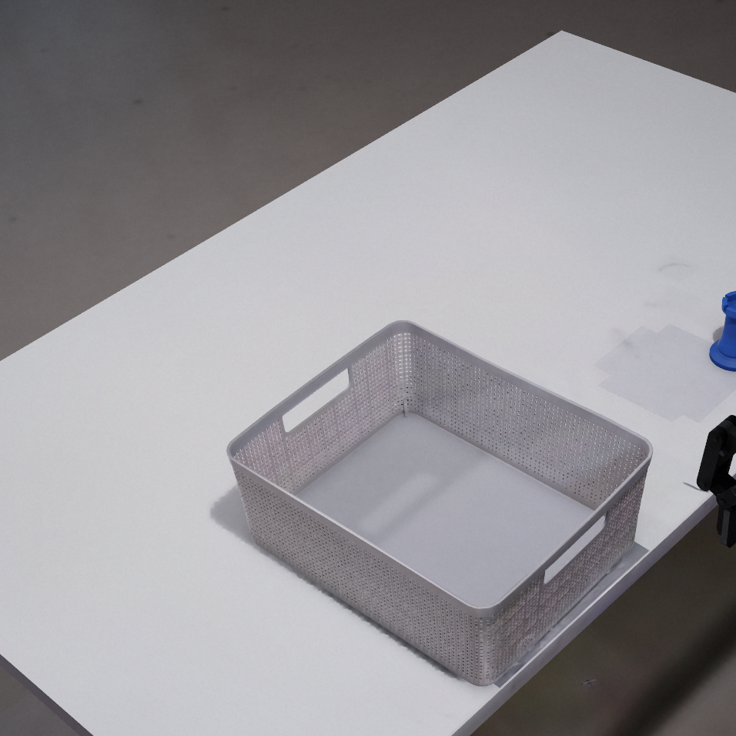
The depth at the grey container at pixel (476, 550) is 1.58 m.
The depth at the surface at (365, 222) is 2.06 m.
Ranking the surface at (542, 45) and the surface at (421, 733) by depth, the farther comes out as the surface at (542, 45).
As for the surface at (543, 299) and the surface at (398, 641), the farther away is the surface at (543, 299).
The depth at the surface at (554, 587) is 1.45 m.
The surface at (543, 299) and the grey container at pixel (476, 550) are 0.44 m apart.
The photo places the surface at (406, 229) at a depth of 2.04 m.
